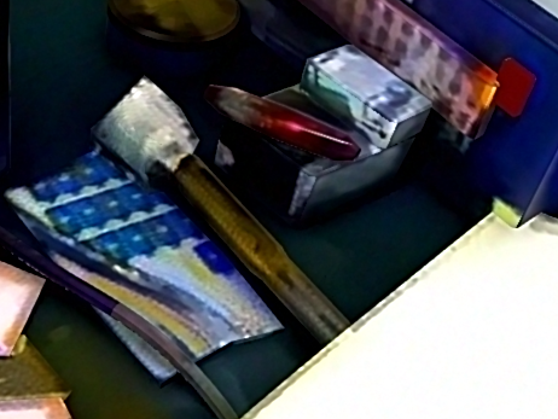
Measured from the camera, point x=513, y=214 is 0.371m away.
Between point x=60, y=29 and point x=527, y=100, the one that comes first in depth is point x=527, y=100.
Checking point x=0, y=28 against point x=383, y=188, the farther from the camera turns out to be point x=383, y=188.
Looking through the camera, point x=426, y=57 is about 0.361m away.
